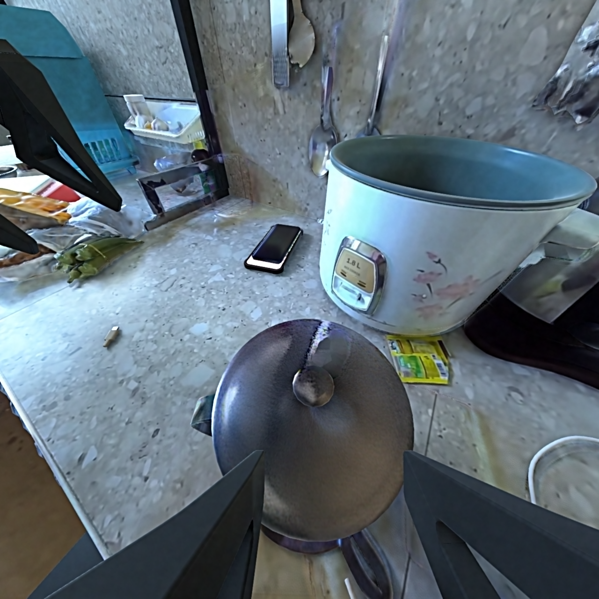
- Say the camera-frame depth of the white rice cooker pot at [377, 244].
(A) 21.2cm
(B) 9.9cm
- A
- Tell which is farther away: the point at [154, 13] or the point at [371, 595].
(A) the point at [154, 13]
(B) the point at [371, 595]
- A
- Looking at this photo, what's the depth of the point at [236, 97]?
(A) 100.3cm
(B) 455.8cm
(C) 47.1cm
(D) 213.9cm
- C
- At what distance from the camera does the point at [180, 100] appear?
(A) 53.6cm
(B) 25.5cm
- A
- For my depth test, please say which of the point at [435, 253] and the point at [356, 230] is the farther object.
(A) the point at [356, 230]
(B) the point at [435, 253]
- A
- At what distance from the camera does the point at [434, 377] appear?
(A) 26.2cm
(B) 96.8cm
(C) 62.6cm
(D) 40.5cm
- A
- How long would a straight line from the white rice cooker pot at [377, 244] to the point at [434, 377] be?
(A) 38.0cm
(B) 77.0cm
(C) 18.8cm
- C
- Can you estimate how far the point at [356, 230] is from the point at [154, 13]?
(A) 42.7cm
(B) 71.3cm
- B
